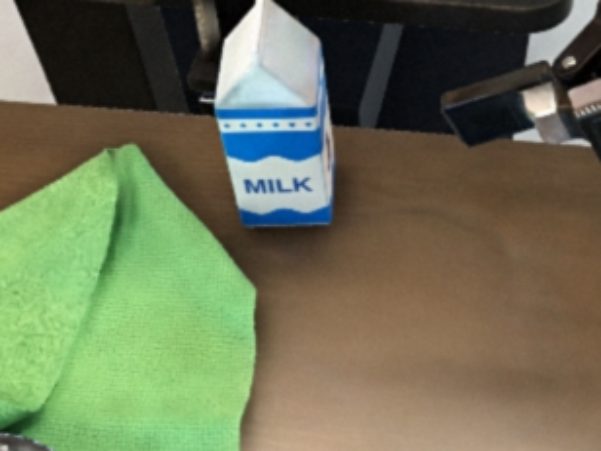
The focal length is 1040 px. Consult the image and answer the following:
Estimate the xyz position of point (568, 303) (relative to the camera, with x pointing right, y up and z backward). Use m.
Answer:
(0.109, -0.032, -0.419)

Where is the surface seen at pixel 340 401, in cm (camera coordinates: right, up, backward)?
(1.6, -6.7, -40.5)

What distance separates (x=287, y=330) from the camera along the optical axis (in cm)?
42.6

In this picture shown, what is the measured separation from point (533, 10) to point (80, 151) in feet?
0.74

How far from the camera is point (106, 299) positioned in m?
0.44

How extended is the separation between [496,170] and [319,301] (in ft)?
0.34

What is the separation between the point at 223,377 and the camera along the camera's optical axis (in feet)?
1.36

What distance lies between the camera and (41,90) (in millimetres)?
1574

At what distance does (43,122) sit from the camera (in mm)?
512

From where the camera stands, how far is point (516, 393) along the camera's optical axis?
39.8cm

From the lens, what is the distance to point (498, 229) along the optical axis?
0.45 m

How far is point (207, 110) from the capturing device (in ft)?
1.85

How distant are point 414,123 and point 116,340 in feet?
2.71

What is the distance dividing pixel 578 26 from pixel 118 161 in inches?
47.85

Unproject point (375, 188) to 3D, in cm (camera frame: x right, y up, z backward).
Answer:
(3.4, 1.7, -46.6)

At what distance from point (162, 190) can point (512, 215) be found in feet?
0.50

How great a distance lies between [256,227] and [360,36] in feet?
2.44

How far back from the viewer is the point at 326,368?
1.358ft
